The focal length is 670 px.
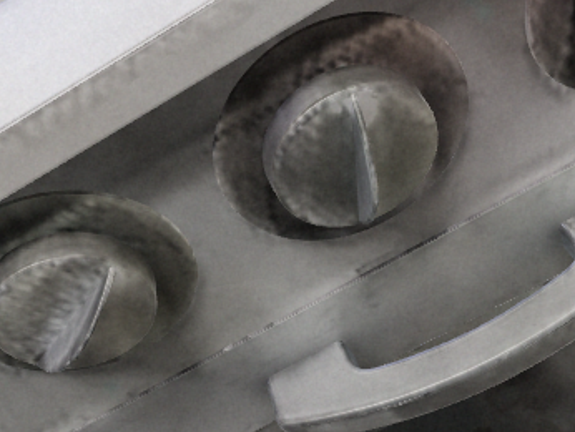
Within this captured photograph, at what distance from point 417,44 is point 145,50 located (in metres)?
0.057

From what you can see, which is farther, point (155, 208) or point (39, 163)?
point (155, 208)

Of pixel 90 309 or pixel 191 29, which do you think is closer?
pixel 191 29

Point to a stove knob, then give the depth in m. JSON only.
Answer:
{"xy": [54, 314], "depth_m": 0.150}

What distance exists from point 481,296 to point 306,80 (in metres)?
0.101

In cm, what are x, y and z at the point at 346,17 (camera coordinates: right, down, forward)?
(1.2, -3.9, 13.2)

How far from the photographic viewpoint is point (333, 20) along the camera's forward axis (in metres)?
0.131

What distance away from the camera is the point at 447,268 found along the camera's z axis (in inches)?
7.53

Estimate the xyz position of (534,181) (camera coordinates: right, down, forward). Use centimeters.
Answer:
(6.6, -0.9, 17.9)

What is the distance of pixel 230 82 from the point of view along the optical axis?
0.442 feet

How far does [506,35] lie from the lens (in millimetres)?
146

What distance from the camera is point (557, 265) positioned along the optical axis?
20.5 cm

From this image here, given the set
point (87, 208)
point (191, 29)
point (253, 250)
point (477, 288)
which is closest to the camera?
point (191, 29)

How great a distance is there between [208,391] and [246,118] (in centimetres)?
9.5

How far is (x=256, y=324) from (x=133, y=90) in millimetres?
85

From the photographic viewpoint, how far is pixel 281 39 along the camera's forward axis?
0.132 metres

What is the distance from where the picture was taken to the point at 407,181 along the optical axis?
15.3 cm

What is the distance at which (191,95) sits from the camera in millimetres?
134
